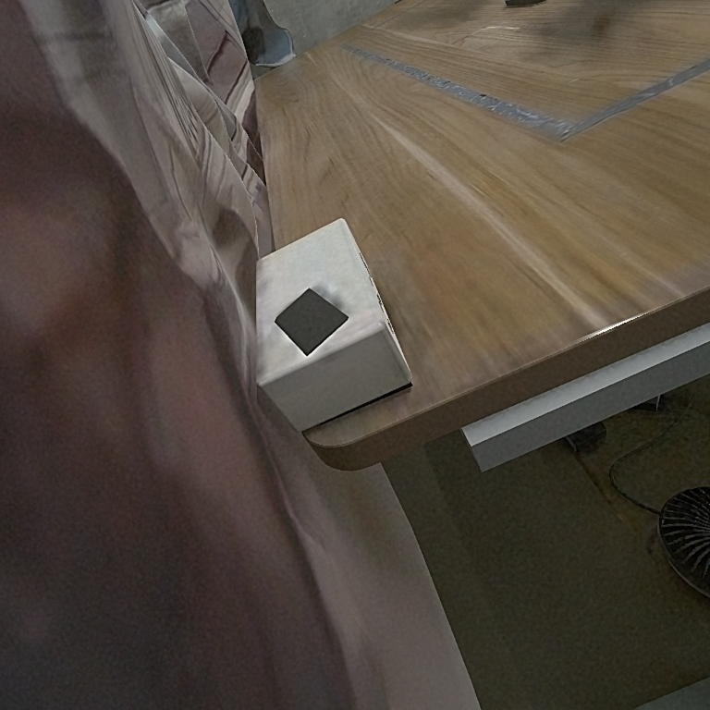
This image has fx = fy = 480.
camera-to-white box near column 324, row 290 distance:
11 inches.
camera-to-spot at pixel column 452, row 47 distance:
30 inches.
camera-to-spot at pixel column 551, row 48 distance:
22 inches.
camera-to-spot at pixel column 555, row 206 distance:
13 inches.
camera-to-spot at pixel column 691, row 559 distance:
33 inches.
camera-to-spot at pixel column 316, row 109 distance:
32 inches.
sensor-to-spot at pixel column 617, row 281 distance:
10 inches.
the spot at pixel column 452, row 124 camera range:
20 inches.
